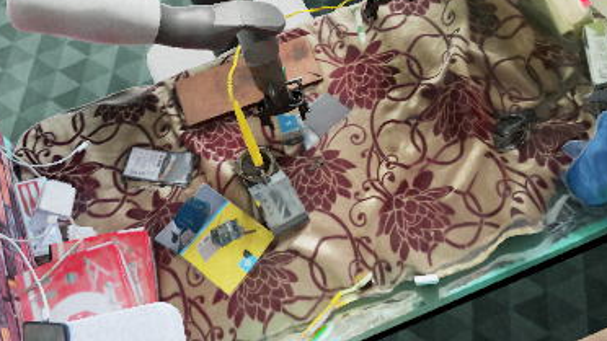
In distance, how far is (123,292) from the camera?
1139mm

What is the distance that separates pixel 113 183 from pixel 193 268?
24.5cm

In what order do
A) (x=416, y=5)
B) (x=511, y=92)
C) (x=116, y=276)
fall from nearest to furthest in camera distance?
(x=116, y=276)
(x=511, y=92)
(x=416, y=5)

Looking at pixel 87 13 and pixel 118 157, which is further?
pixel 118 157

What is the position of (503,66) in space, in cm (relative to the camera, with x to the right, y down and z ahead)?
(39.0, -20.4, 133.8)

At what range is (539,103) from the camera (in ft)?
4.267

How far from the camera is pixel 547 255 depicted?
1.184 meters

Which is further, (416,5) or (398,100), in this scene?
(416,5)

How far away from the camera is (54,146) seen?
4.586ft

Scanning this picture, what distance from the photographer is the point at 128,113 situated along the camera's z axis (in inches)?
55.59

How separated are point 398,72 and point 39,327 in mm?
789

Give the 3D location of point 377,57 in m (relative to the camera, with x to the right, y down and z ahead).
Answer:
(0.150, -0.227, 1.387)

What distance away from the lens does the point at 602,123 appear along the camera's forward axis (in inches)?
47.04

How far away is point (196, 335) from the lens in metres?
1.201

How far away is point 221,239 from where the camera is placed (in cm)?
126.0

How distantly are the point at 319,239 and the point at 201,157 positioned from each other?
0.928ft

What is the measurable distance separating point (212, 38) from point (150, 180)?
1.315 ft
